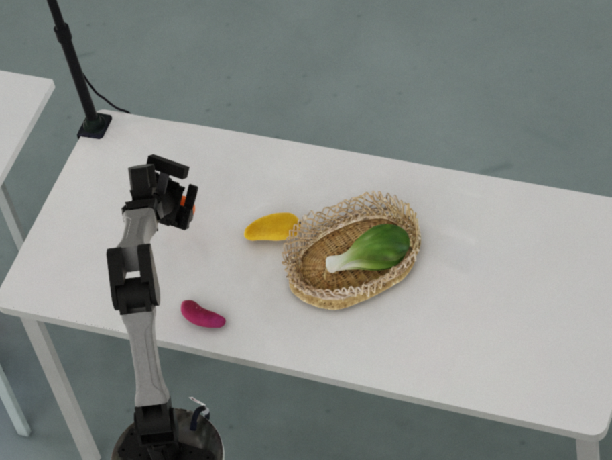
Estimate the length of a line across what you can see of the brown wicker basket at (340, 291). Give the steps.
Actual size ≈ 30.5 cm
Edge pixels: (287, 272), (419, 228)
Size in pixels = √((419 - 287)² + (272 - 228)²) = 139 px
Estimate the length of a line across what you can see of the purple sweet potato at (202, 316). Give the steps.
Actual size ≈ 10.1 cm
Edge pixels: (181, 305), (221, 327)
Size in pixels = √((221 - 181)² + (327 - 305)²) = 46 px
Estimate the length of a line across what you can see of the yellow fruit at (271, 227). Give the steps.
Actual size ≈ 6.0 cm
Edge pixels: (271, 213), (271, 240)
Size in pixels = 240 - 213 = 27 px
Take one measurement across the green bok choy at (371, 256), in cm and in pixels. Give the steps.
Actual size ≈ 8.6 cm
Edge pixels: (358, 237), (380, 270)
Size in pixels = √((380 - 358)² + (270 - 237)²) = 40 px
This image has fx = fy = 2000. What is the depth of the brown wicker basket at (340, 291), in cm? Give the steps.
Depth = focal length × actual size / size in pixels = 2000 × 30.5 / 139 = 438.8 cm
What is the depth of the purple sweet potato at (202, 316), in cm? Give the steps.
Depth = focal length × actual size / size in pixels = 2000 × 10.1 / 46 = 439.1 cm
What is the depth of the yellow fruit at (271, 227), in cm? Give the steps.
Depth = focal length × actual size / size in pixels = 2000 × 6.0 / 27 = 444.4 cm
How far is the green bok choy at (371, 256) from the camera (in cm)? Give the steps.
Depth = focal length × actual size / size in pixels = 2000 × 8.6 / 40 = 430.0 cm
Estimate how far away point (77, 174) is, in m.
4.696
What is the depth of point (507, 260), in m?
4.339
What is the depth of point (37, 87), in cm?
489.6
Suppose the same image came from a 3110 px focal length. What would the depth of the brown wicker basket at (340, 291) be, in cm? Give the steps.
Depth = focal length × actual size / size in pixels = 3110 × 30.5 / 139 = 682.4 cm
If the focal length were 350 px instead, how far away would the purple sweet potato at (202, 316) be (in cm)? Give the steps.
Depth = focal length × actual size / size in pixels = 350 × 10.1 / 46 = 76.8 cm
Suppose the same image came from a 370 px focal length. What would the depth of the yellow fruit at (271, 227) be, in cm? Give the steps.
Depth = focal length × actual size / size in pixels = 370 × 6.0 / 27 = 82.2 cm
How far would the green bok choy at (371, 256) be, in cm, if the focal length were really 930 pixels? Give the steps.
Depth = focal length × actual size / size in pixels = 930 × 8.6 / 40 = 199.9 cm
